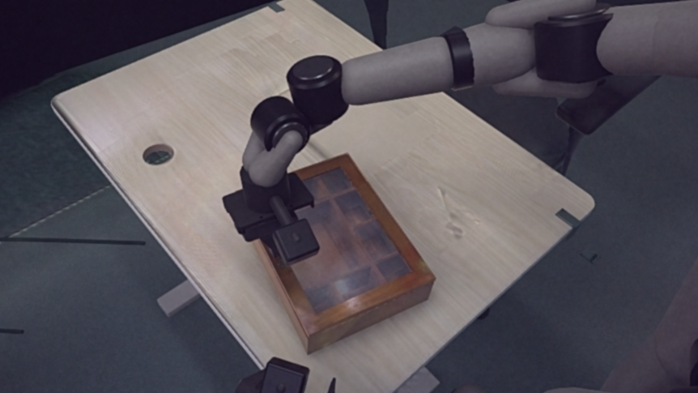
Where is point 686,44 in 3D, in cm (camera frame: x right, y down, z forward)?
(29.9, -13.4, 50.6)

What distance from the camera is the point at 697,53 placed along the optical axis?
1.645 feet

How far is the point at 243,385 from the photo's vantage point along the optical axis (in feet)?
2.037

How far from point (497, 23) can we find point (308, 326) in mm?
423

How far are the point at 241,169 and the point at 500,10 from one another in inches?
13.53

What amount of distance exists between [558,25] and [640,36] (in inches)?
2.93

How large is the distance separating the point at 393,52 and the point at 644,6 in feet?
0.810

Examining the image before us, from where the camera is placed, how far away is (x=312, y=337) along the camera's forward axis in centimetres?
71.8

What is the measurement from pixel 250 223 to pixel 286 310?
6.87 inches

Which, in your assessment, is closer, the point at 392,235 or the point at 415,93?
the point at 415,93

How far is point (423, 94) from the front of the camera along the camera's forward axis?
2.091ft

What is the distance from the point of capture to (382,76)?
61.4 centimetres

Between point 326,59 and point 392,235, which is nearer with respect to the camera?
point 326,59

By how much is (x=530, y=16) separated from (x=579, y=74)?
0.080 meters

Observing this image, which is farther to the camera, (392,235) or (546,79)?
(392,235)

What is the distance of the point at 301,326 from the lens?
0.726 meters

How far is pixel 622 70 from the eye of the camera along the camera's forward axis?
1.846 ft

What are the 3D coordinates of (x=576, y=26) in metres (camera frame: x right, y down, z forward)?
(0.222, -0.166, 0.555)

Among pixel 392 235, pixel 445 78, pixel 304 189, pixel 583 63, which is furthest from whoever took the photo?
pixel 392 235

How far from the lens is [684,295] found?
418mm

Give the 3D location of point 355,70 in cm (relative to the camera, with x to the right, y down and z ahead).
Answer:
(0.7, -13.9, 61.7)

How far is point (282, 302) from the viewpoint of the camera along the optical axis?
794 millimetres

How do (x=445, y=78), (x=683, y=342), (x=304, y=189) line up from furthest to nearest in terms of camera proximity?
(x=304, y=189), (x=445, y=78), (x=683, y=342)
